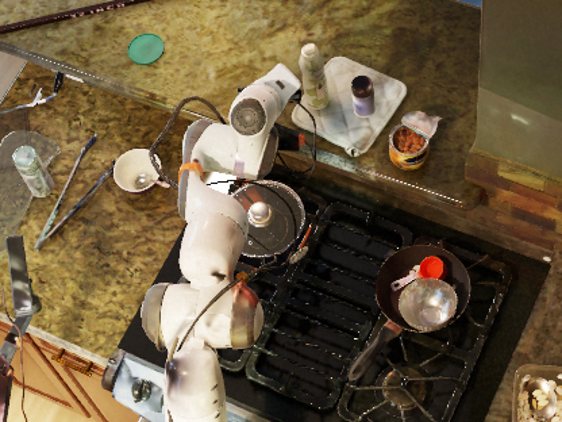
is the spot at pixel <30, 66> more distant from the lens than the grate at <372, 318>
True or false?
True.
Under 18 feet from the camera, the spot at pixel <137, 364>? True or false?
True.
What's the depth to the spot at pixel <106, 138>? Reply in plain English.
Depth: 10.0 feet.
